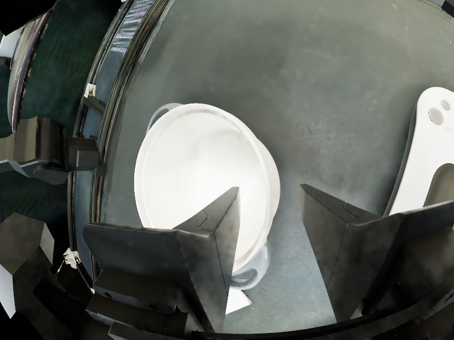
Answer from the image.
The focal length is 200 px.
The TCP must translate sideways to align with the surface at <311, 126>, by 3.7cm to the right.
The surface at <317, 90> has a depth from the camera of 14.6cm.
In the left-right direction, the surface at <317, 90> is displaced from the claw by 4.3cm to the right.
In the pointing direction, the distance still to close between the jaws and the surface at <311, 126> is 5.3cm.
